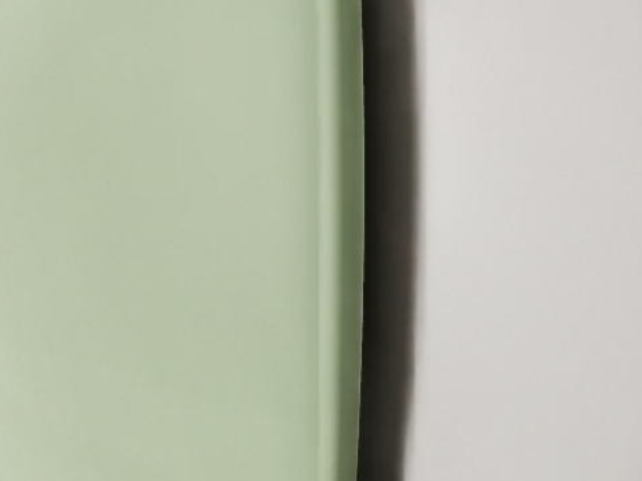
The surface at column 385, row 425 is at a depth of 3.1 in.
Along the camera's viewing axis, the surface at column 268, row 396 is 3.4 in out.
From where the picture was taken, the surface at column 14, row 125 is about 4.7 in away.
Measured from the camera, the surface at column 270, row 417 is 3.4 in away.
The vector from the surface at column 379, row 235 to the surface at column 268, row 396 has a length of 1.5 in.
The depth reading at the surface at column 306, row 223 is 3.0 in.
